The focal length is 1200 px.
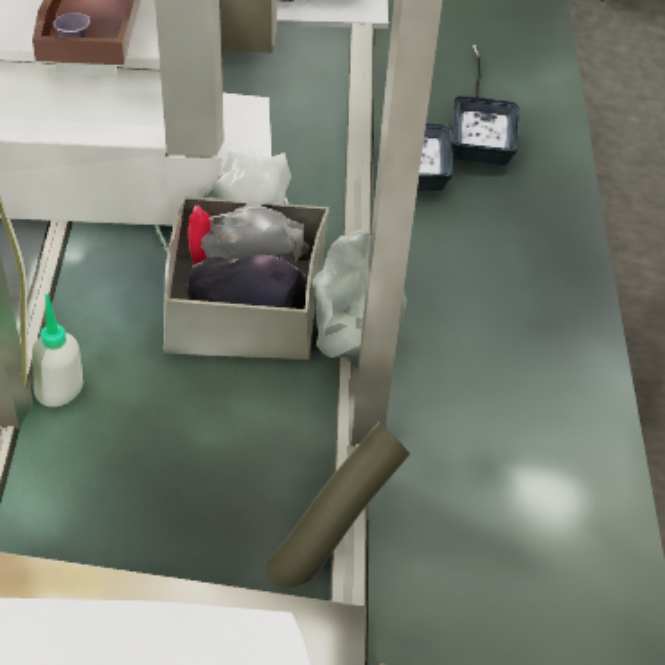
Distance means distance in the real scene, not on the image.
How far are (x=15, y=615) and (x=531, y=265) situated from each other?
84.9 centimetres

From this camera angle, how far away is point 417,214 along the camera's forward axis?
1.80m

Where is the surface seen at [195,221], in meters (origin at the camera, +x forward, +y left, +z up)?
(1.616, 0.185, 0.149)

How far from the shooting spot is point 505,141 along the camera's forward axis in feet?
6.16

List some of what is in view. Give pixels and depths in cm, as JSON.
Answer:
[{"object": "squeeze bottle", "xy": [58, 380], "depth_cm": 151.4}]

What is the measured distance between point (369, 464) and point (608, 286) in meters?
0.54

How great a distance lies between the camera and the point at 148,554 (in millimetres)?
1433

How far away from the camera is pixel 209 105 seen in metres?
1.56

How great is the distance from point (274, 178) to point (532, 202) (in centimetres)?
44.0

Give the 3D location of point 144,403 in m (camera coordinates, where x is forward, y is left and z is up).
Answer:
(1.565, 0.240, -0.089)

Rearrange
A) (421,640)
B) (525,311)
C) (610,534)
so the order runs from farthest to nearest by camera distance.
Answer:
(525,311) > (610,534) > (421,640)

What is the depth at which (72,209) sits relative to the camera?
1.73 meters

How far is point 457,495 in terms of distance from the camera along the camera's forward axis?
1499 mm

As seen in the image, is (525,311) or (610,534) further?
(525,311)

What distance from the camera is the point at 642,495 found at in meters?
1.51

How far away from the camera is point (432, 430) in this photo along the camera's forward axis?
155.8 centimetres

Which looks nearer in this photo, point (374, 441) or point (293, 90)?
point (374, 441)

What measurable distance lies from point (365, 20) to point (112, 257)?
2.245ft
